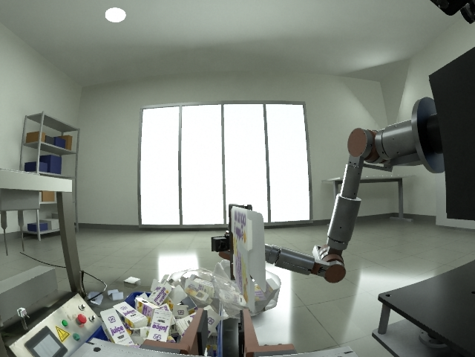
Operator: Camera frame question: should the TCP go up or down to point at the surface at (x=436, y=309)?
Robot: I'd say down.
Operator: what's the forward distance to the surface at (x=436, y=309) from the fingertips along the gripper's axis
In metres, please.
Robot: 0.110 m more.
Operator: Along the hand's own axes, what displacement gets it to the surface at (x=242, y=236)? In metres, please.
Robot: 0.016 m right, 0.060 m up and 0.082 m forward in the hand's frame.
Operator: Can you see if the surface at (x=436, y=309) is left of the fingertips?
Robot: No.
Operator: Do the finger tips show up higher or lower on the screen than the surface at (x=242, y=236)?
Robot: The finger tips are lower in the shot.
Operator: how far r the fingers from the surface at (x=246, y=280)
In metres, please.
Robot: Approximately 0.070 m.
